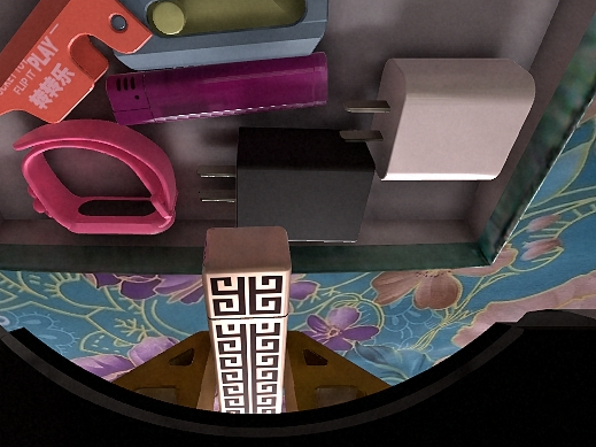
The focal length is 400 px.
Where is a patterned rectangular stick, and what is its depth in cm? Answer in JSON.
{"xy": [250, 365], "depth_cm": 9.9}
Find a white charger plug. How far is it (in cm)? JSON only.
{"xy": [459, 138], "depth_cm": 13.7}
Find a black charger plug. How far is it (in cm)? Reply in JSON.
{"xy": [291, 197], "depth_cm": 15.0}
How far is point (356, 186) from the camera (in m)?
0.147
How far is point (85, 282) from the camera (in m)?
0.231
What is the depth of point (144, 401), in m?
0.015
